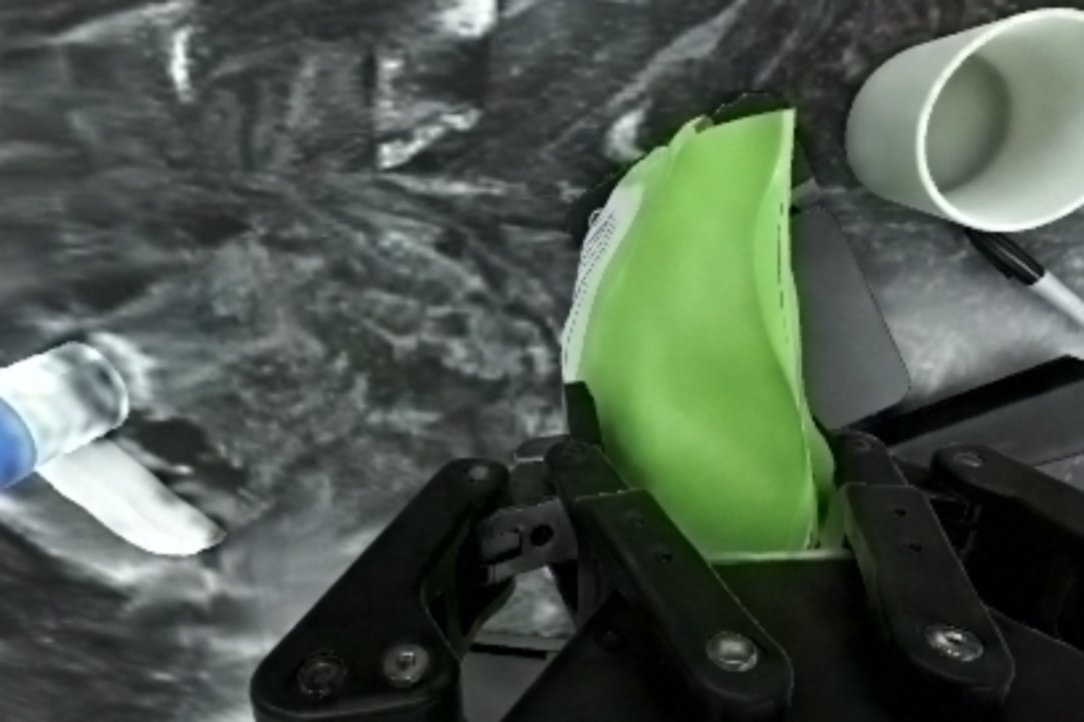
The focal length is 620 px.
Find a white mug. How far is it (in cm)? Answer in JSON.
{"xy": [976, 161], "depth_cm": 32.7}
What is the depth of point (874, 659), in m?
0.077
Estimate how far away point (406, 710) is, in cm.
6.9
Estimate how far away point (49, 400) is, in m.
0.398
